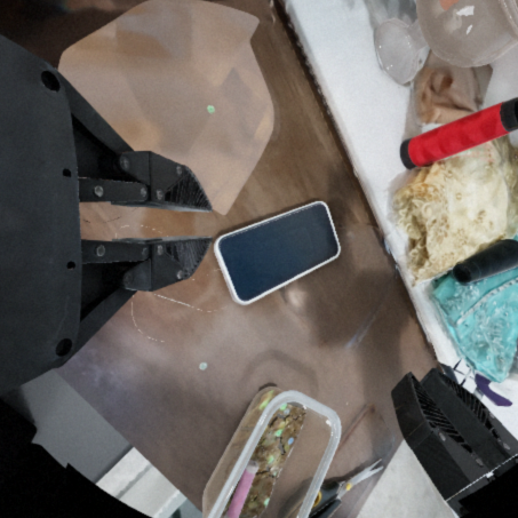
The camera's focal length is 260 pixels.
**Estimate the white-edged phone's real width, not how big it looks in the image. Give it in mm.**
79 mm

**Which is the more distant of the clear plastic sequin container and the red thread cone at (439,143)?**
the red thread cone

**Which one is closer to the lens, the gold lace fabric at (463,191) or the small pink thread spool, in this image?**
the small pink thread spool

